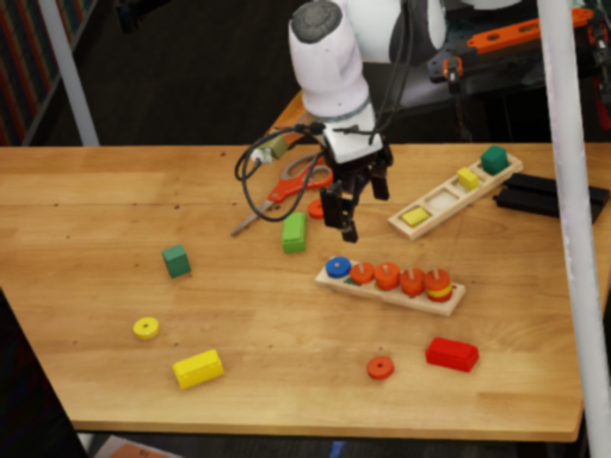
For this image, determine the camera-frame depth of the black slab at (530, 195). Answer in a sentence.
It's 3.31 metres away.

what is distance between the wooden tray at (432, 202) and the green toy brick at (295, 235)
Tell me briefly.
~0.21 metres

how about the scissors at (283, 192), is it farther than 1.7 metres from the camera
yes

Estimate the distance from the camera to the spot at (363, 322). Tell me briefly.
Somewhere near 3.20 metres.

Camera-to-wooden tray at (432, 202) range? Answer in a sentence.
The depth is 3.36 metres.

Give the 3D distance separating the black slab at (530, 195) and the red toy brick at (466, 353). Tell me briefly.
Best guess: 0.34 metres.

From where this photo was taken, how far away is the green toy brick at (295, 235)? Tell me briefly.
About 3.34 metres from the camera.

